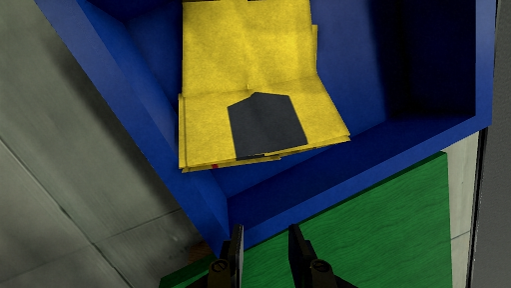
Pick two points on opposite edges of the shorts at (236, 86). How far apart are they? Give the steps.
True size ≈ 14.9 cm
Opposite edges: (181, 86), (324, 86)
Size in pixels = 324 - 181 = 143 px
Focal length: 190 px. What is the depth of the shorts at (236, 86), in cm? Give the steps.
Depth = focal length · true size / size in pixels = 190 · 14.9 / 143 = 19.8 cm
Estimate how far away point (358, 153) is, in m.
0.239
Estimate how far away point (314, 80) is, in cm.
21.1
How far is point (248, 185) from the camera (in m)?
0.270
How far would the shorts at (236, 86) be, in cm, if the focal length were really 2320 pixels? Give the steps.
Depth = focal length · true size / size in pixels = 2320 · 14.9 / 143 = 241.7 cm
